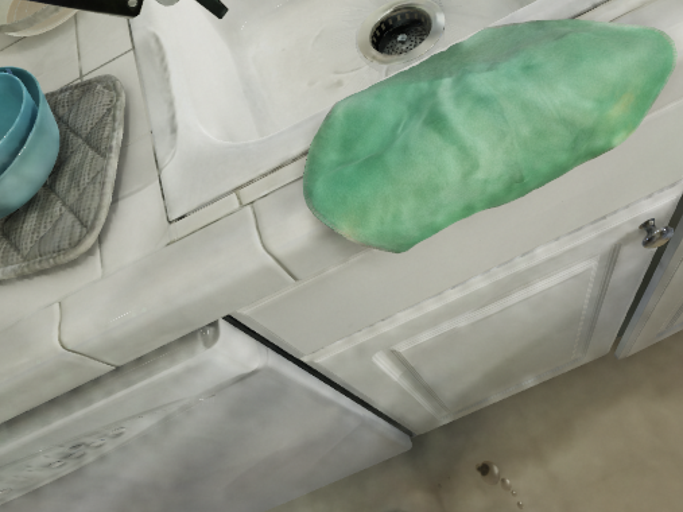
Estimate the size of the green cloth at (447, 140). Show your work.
Actual span ≈ 23.3 cm
Opposite edges: (310, 209), (664, 32)
Span in pixels = √((664 − 310)² + (209 − 32)²) = 396 px
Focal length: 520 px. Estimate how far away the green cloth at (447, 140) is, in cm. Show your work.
Depth = focal length × actual span / span in pixels = 520 × 23.3 / 396 = 30.6 cm
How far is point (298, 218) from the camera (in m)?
0.336
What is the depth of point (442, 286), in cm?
49.5
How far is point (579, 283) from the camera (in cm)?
61.6
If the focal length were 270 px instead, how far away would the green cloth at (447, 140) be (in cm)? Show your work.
Depth = focal length × actual span / span in pixels = 270 × 23.3 / 396 = 15.9 cm
